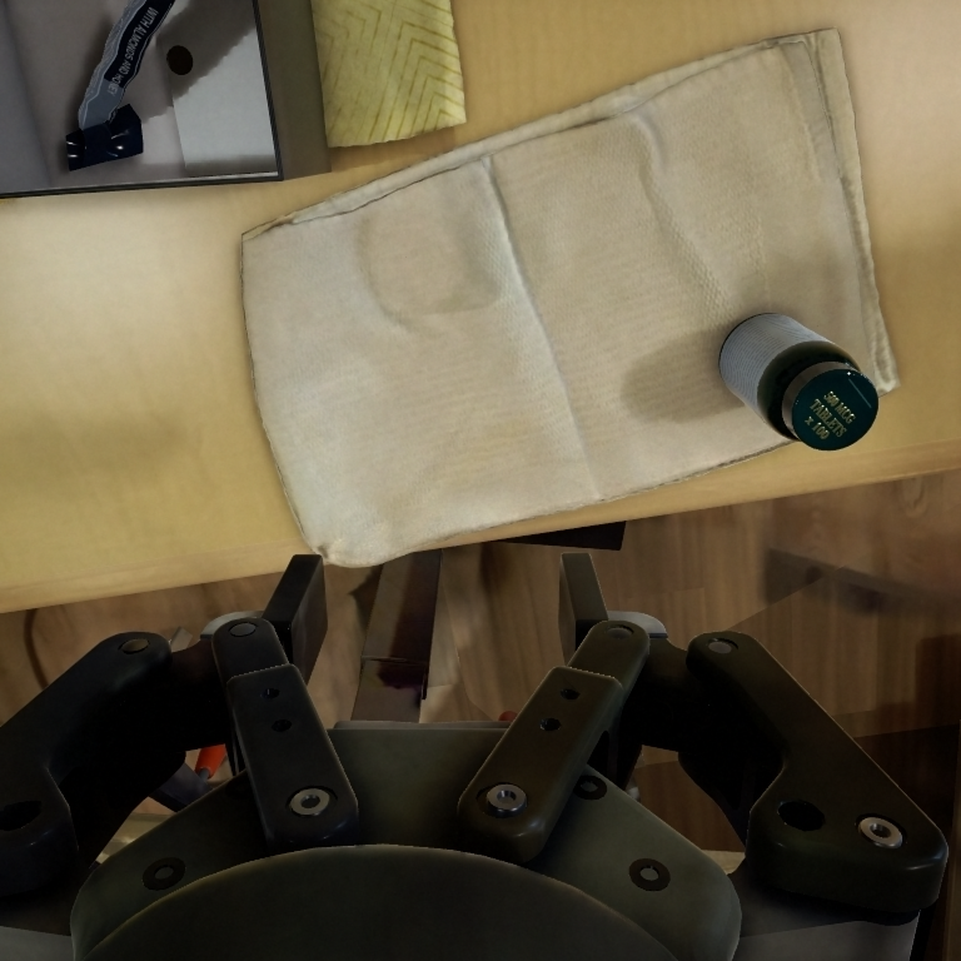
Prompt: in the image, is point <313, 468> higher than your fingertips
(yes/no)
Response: Yes.

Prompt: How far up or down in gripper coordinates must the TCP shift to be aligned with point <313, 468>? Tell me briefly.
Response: You'd move 5.6 cm down.

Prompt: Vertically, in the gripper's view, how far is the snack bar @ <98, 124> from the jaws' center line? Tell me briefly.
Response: Move 13.1 cm up.

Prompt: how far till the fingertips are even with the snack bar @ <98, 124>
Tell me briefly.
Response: About 23.5 cm.

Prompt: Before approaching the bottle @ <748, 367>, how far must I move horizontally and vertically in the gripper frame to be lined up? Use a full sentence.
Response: The gripper should go 14.8 cm to the right and 1.5 cm up.

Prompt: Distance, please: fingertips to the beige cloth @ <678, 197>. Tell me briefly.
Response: Something like 30.8 cm.

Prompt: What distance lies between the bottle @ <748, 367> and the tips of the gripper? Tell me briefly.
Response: roughly 26.7 cm

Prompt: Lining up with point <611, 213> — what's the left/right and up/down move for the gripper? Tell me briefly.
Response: 8.0 cm to the right and 9.0 cm up, roughly.

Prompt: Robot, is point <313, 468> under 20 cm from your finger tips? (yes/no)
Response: no

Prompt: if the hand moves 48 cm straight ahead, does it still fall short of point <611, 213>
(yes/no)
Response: no

